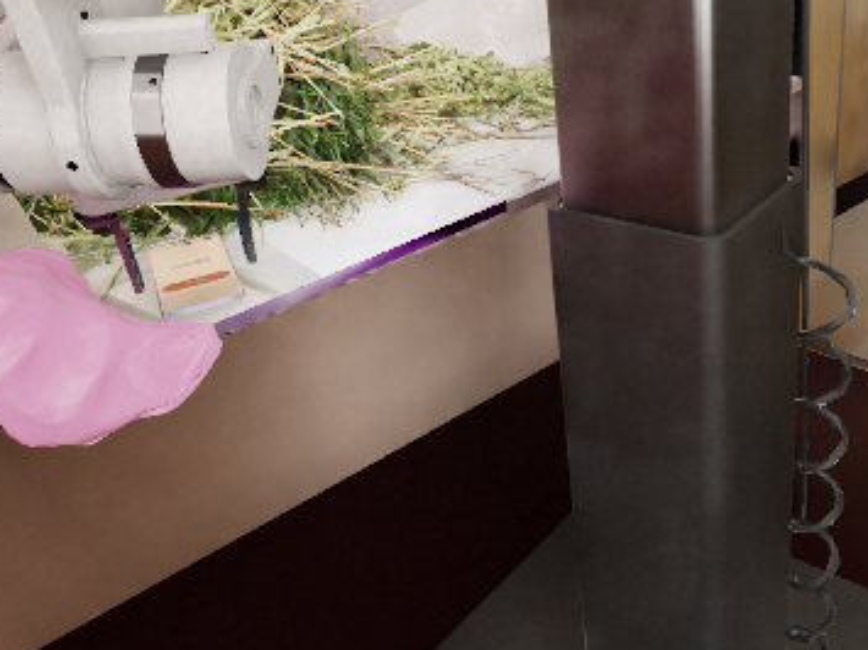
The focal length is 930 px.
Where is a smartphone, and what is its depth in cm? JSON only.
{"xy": [174, 272], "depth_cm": 90.6}
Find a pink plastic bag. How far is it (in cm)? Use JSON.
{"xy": [30, 367], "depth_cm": 72.5}
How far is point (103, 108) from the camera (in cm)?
41.1
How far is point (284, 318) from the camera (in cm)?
159.6
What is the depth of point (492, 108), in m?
1.313
